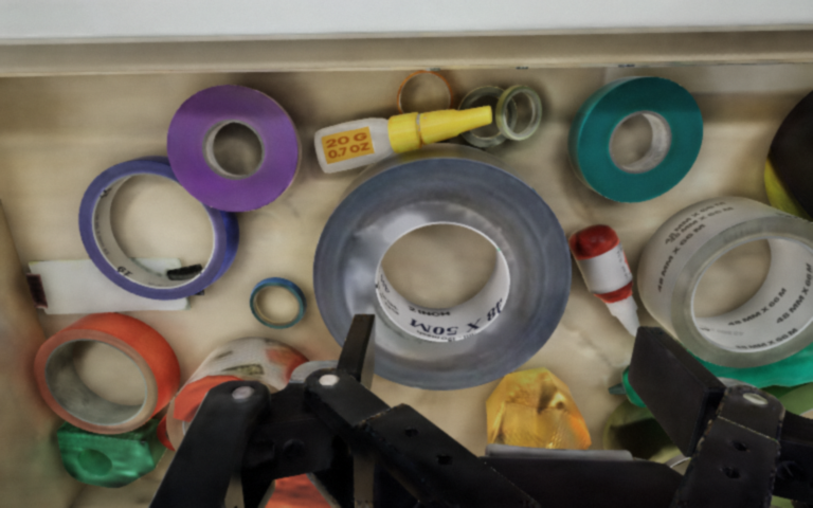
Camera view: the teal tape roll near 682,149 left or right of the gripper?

right

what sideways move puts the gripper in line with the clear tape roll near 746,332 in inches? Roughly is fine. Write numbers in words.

right: seven inches

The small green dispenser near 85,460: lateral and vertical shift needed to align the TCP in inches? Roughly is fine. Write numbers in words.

left: eleven inches / down: seven inches

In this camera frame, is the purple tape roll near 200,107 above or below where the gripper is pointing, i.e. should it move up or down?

up

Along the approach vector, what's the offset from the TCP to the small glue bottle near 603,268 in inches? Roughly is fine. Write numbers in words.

five inches

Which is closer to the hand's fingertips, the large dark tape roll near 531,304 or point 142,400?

the large dark tape roll near 531,304

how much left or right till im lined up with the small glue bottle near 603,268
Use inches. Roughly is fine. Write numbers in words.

right: three inches

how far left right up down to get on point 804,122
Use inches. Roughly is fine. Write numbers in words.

right: eight inches / up: three inches

